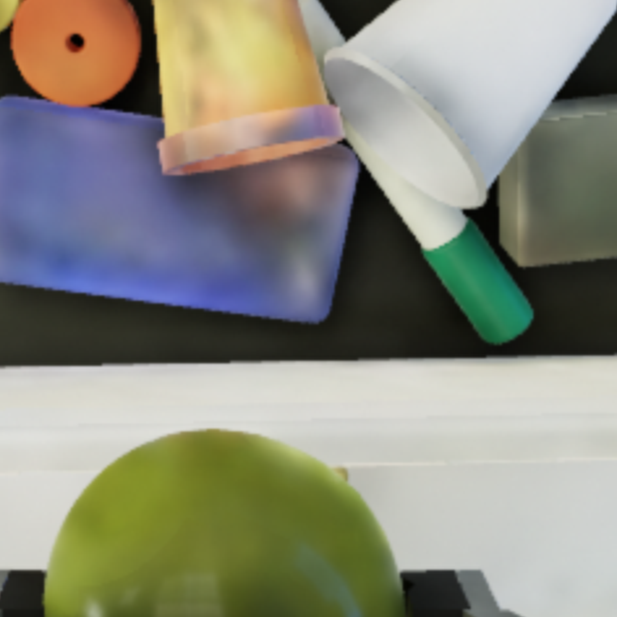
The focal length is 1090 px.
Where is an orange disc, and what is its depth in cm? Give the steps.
Pixel: (84, 9)
Edges: (13, 40), (141, 40)
Span in the image = 141 - 13 = 128 px
True span ~ 3.6 cm
Depth = focal length * true span / span in the image = 1090 * 3.6 / 128 = 30.7 cm
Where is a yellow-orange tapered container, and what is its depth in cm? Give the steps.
Pixel: (257, 69)
Edges: (159, 62), (308, 32)
Span in the image = sqrt((308 - 159)**2 + (62 - 32)**2) = 152 px
True span ~ 3.9 cm
Depth = focal length * true span / span in the image = 1090 * 3.9 / 152 = 28.0 cm
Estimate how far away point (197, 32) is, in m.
0.27
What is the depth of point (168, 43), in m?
0.28
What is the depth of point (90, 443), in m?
0.25
